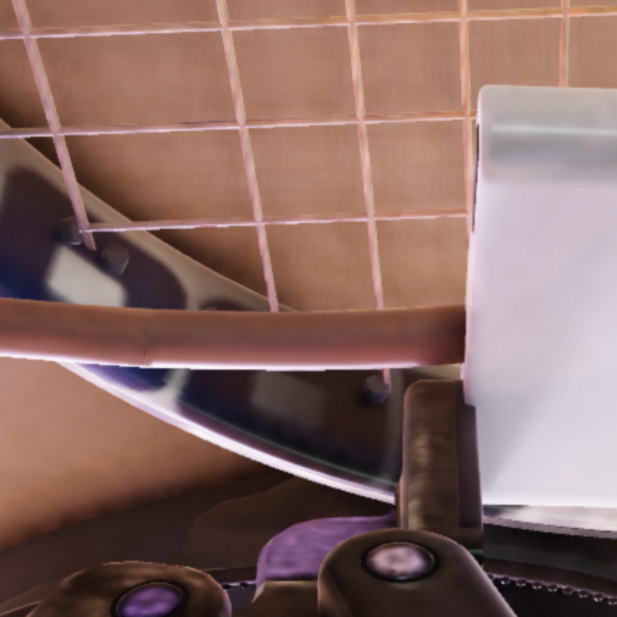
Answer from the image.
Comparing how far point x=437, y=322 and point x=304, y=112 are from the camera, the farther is point x=304, y=112.
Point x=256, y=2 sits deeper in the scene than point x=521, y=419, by 2.9 centimetres.
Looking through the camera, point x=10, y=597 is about 25.9 centimetres away.
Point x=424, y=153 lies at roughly 19.9 centimetres from the camera.
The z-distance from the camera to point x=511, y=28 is 18.2 centimetres.
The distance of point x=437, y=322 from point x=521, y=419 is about 1.3 centimetres.
